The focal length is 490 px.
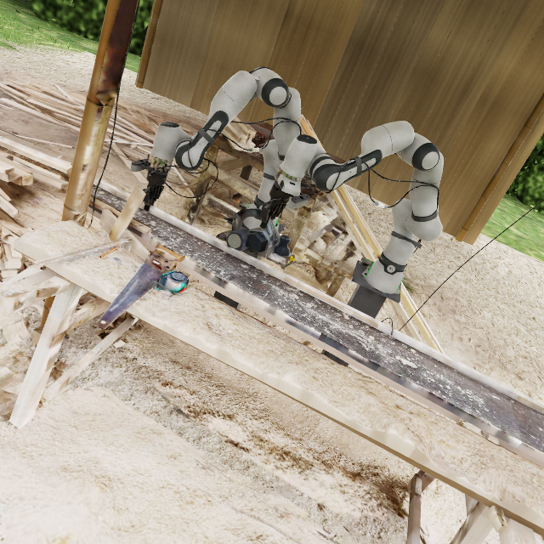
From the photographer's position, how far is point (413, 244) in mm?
2065

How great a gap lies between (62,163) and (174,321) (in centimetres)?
223.6

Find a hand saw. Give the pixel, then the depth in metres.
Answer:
[146, 274], 1.562 metres

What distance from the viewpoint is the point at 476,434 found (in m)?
1.513

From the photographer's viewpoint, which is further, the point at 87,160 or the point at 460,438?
the point at 87,160

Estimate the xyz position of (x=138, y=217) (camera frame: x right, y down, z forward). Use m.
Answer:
(-0.526, -0.217, 1.917)

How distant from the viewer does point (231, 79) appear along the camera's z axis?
1.780m

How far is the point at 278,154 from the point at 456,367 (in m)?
1.085

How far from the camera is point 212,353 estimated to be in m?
1.394

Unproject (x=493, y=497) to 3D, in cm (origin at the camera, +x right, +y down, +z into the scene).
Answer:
(59.4, 60.6, 130.3)

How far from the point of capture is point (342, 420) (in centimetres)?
135.5

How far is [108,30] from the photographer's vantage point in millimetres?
1437

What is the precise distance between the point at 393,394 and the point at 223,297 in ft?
3.608

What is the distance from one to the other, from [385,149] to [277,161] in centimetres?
50.3

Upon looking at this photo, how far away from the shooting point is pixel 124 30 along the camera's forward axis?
4.698 feet

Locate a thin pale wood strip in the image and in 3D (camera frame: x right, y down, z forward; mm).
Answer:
(291, 282), at (78, 41, 1889)

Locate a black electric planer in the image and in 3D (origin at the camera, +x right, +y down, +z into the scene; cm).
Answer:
(250, 241), at (-7.9, -10.9, 175.8)

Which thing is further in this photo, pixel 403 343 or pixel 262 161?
pixel 262 161

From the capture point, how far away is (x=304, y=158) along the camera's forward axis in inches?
63.74

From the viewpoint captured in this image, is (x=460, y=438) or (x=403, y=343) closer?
(x=460, y=438)
